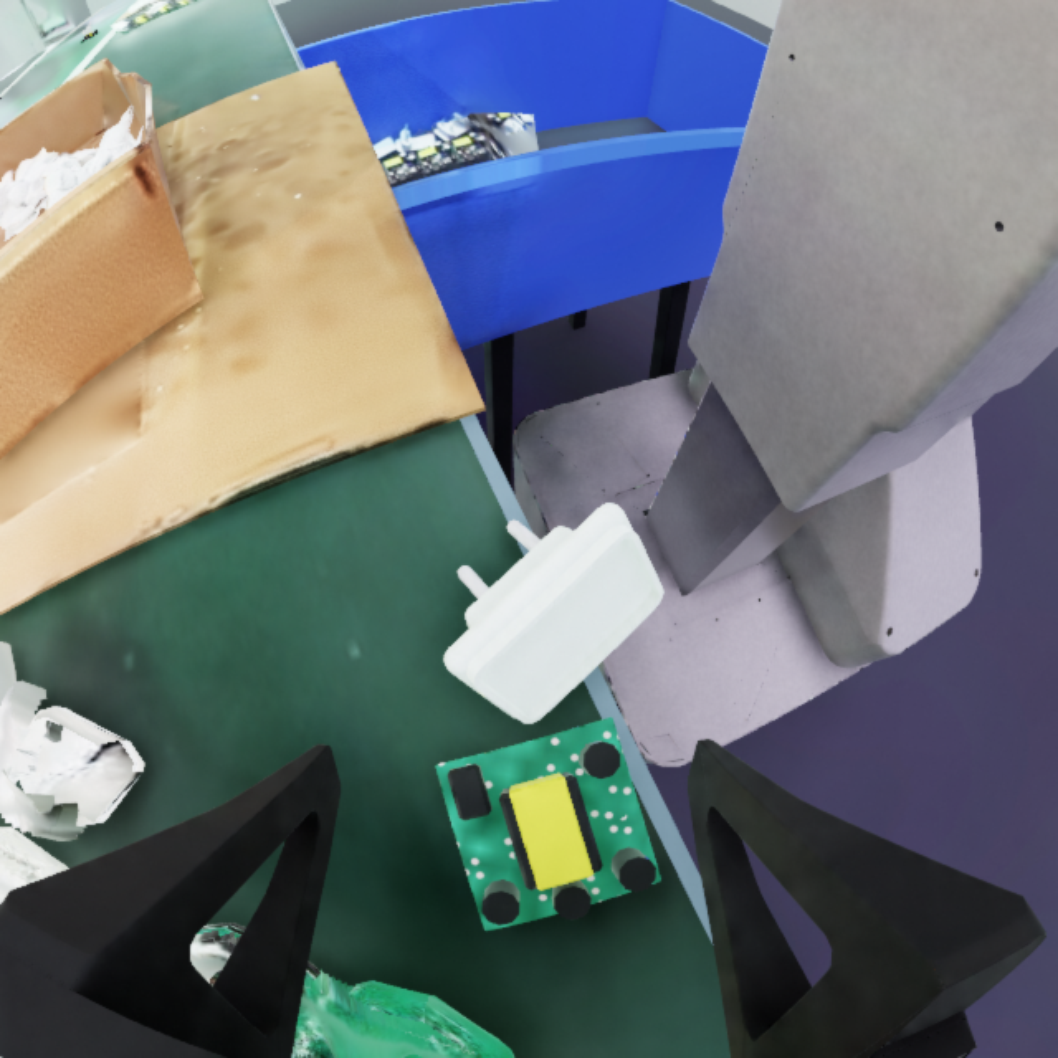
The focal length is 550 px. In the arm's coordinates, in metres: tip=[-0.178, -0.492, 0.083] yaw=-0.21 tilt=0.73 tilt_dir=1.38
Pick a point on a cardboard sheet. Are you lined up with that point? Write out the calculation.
Cardboard sheet: at (296, 286)
Where the gripper would land, going straight down: (514, 766)
Offset right in the picture ≈ -0.090 m
Offset up in the picture ≈ 0.165 m
Picture right, in the arm's axes = (cos(yaw), sin(yaw)) = (cos(-0.21), sin(-0.21)) = (0.978, -0.208)
Picture up, in the arm's axes = (-sin(yaw), cos(yaw)) = (0.208, 0.978)
Move = offset right * picture right + offset up * picture up = -0.090 * (0.978, -0.208) + 0.165 * (0.208, 0.978) = (-0.054, 0.180) m
Target = tip + move = (-0.178, -0.492) + (-0.054, 0.180) = (-0.232, -0.312) m
Distance to move = sqrt((-0.054)^2 + 0.180^2) = 0.188 m
Lined up (within 0.02 m)? 0.188 >= 0.02, so no
